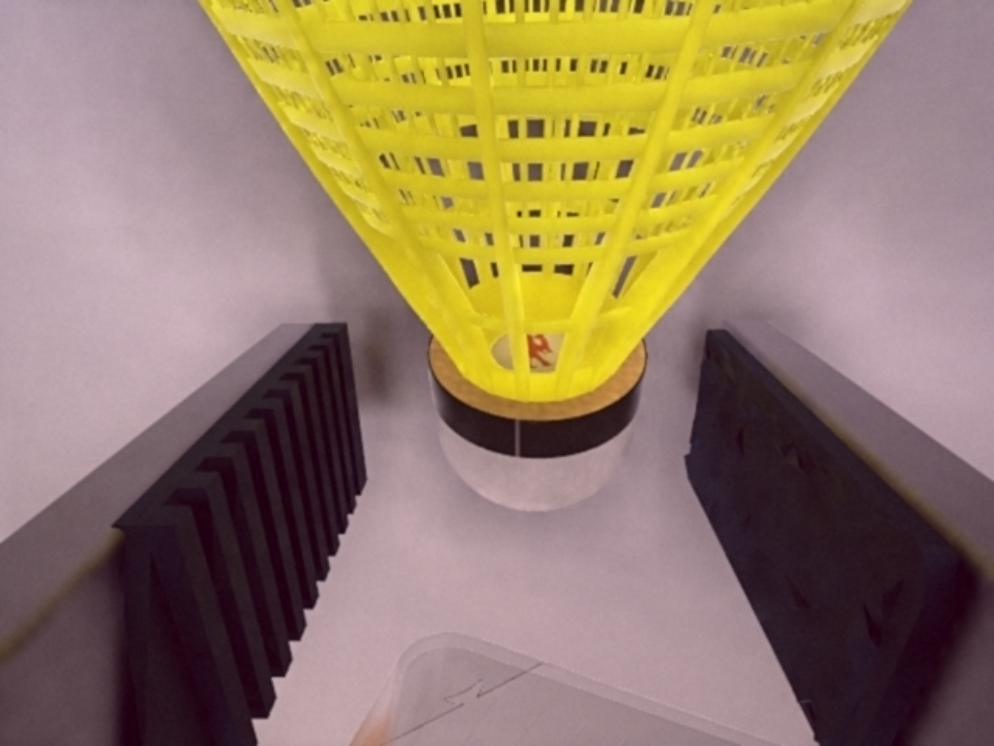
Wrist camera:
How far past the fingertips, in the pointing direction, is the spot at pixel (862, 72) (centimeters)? 1.3 cm
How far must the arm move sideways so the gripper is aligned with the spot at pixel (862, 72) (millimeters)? 43 mm right
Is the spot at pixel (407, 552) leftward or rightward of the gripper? Left
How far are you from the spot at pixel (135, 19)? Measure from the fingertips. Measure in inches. 2.7 in
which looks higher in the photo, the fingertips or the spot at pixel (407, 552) The fingertips
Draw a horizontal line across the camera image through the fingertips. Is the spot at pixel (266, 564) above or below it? Below
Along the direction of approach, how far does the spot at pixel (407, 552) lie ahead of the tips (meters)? 0.013 m
